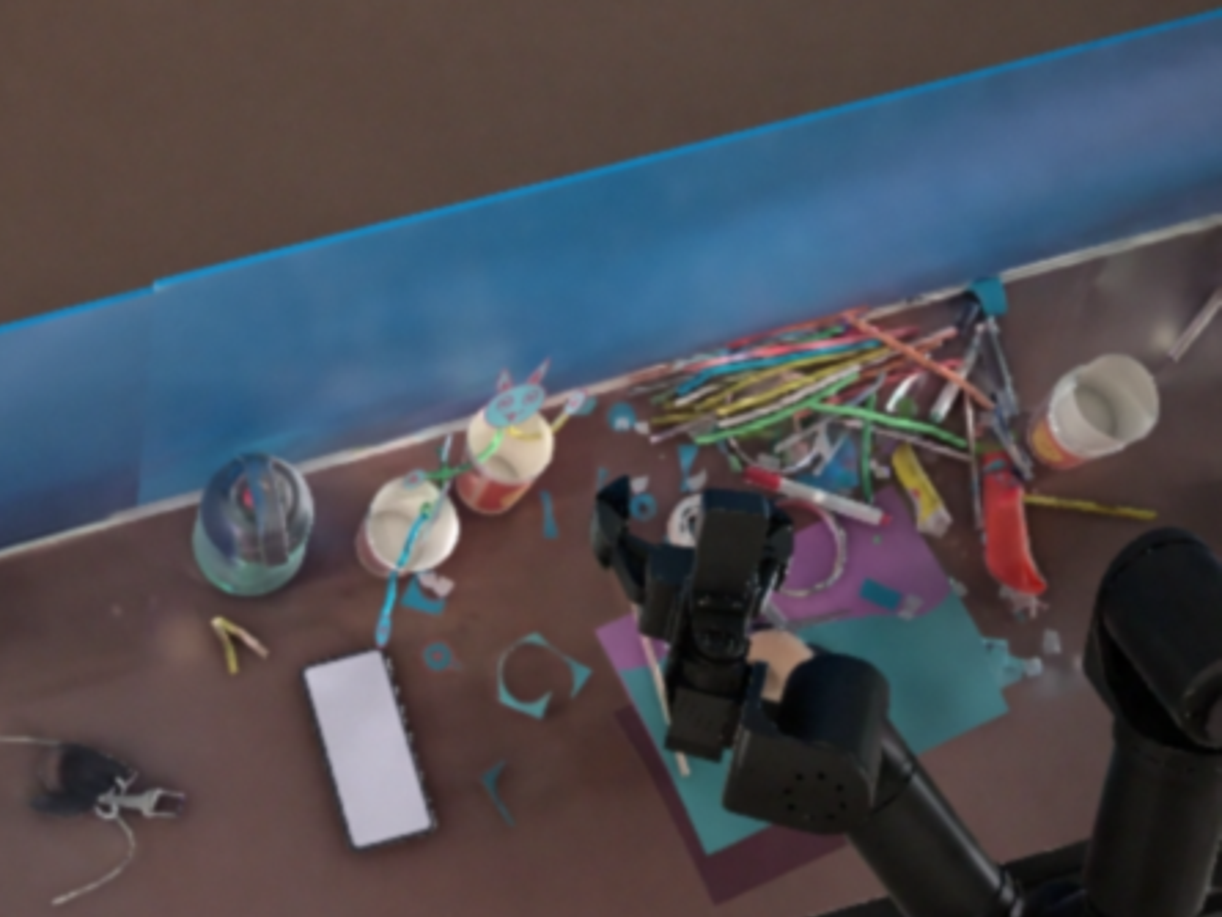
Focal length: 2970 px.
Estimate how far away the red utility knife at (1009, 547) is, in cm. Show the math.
Actual span ~ 10.4 cm
Endpoints: (992, 475), (1020, 592)
Apparent span = sqrt((1020 - 992)**2 + (592 - 475)**2) = 120 px
Depth = focal length * actual span / apparent span = 2970 * 10.4 / 120 = 257.4 cm
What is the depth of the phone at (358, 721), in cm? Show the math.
Actual span ~ 16.0 cm
Endpoints: (340, 656), (393, 842)
Apparent span = sqrt((393 - 340)**2 + (842 - 656)**2) = 193 px
Depth = focal length * actual span / apparent span = 2970 * 16.0 / 193 = 246.2 cm
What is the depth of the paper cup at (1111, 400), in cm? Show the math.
Actual span ~ 8.9 cm
Endpoints: (1052, 425), (1154, 384)
Apparent span = sqrt((1154 - 1052)**2 + (425 - 384)**2) = 110 px
Depth = focal length * actual span / apparent span = 2970 * 8.9 / 110 = 240.3 cm
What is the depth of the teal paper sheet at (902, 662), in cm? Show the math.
Actual span ~ 17.3 cm
Endpoints: (843, 561), (947, 738)
Apparent span = sqrt((947 - 843)**2 + (738 - 561)**2) = 205 px
Depth = focal length * actual span / apparent span = 2970 * 17.3 / 205 = 250.6 cm
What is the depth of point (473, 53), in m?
2.613
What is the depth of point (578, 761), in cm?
246.8
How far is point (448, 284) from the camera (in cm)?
211.6
